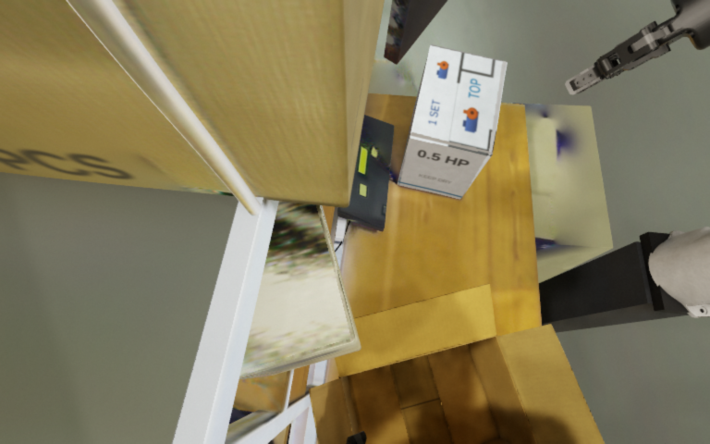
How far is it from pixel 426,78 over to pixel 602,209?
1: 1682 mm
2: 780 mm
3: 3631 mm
2
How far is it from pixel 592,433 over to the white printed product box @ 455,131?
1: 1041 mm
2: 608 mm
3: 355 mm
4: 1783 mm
2
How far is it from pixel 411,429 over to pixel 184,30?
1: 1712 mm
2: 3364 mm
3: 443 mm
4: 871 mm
4
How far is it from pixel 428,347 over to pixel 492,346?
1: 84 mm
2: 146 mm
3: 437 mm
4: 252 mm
2
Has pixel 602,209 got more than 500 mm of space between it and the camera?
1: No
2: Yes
2
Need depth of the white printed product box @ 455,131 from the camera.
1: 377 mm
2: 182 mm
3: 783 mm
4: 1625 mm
3
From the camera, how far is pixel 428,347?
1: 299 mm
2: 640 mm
2
